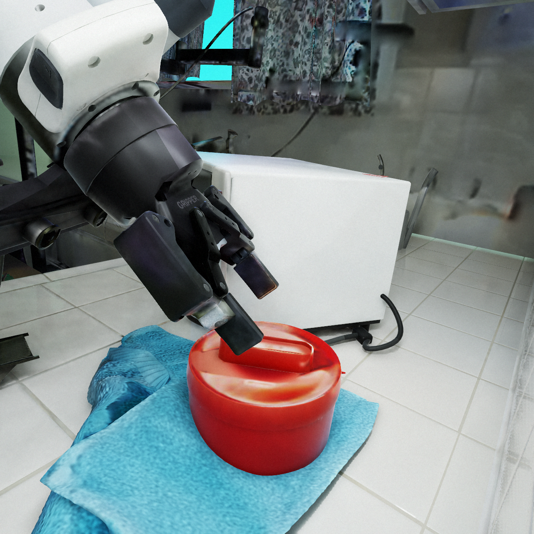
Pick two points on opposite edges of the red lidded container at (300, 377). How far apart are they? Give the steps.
Physical size ≈ 12.9 cm
Edge pixels: (239, 469), (278, 322)
Apparent size = √((278 − 239)² + (469 − 322)²) = 152 px
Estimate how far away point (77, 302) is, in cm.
50.2
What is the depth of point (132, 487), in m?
0.221
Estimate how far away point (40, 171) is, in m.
1.692
